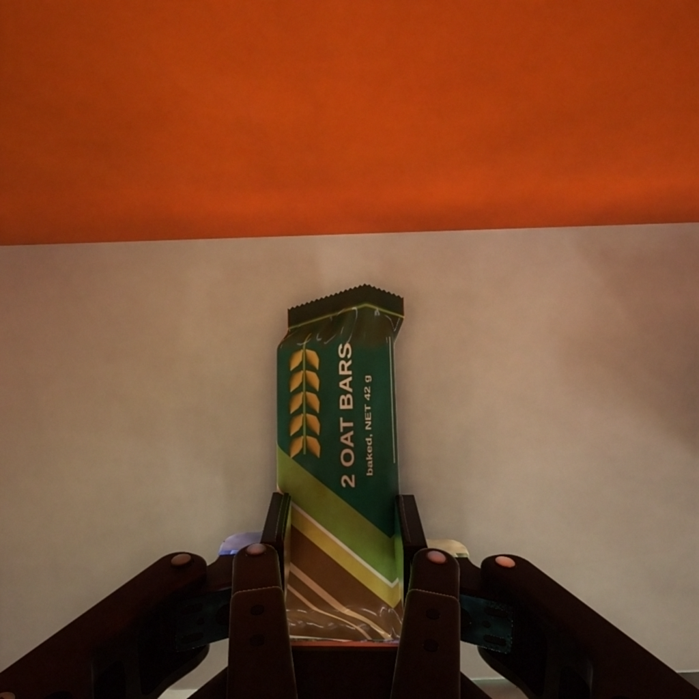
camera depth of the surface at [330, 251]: 24.5 cm
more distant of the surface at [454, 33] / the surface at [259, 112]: the surface at [259, 112]
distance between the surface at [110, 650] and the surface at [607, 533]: 18.5 cm
